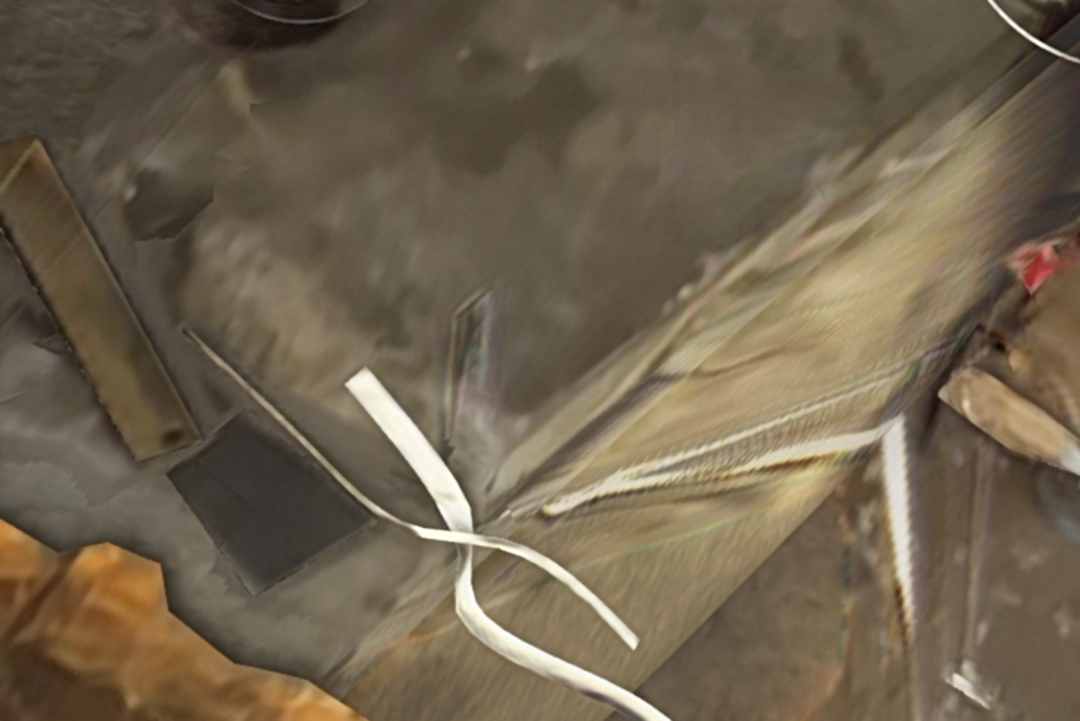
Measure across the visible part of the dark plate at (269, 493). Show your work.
Actual span ≈ 5.2 cm
Edges: (209, 536), (311, 465)
Apparent span = √((311 - 209)² + (536 - 465)²) = 124 px
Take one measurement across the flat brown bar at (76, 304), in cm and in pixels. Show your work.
Actual span ≈ 3.2 cm
Edges: (52, 318), (116, 283)
Apparent span = √((116 - 52)² + (318 - 283)²) = 73 px
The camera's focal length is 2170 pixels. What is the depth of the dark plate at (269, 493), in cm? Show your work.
Distance from the camera = focal length × actual span / apparent span = 2170 × 5.2 / 124 = 91.0 cm
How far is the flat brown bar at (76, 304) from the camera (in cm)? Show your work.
Distance from the camera = focal length × actual span / apparent span = 2170 × 3.2 / 73 = 95.1 cm
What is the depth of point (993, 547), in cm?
127.5
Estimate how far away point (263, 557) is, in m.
0.833
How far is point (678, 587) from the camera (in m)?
1.126
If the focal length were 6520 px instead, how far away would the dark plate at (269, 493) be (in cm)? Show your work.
Distance from the camera = focal length × actual span / apparent span = 6520 × 5.2 / 124 = 273.4 cm
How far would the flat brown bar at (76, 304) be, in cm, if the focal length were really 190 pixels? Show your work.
Distance from the camera = focal length × actual span / apparent span = 190 × 3.2 / 73 = 8.3 cm
